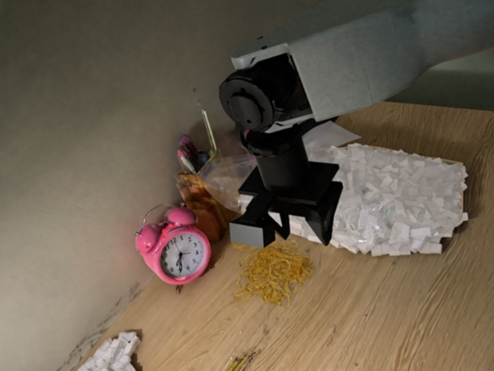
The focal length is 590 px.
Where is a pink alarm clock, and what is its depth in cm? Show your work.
Pixel: (168, 244)
Endpoints: (146, 264), (197, 228)
Apparent size = sqrt((197 - 146)^2 + (264 - 228)^2) = 62 px
True size ≈ 9.2 cm
Distance = focal length * true size / apparent size = 590 * 9.2 / 62 = 87.5 cm
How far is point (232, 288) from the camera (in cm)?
86.6
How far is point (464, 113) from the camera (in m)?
1.033
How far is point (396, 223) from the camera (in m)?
0.818
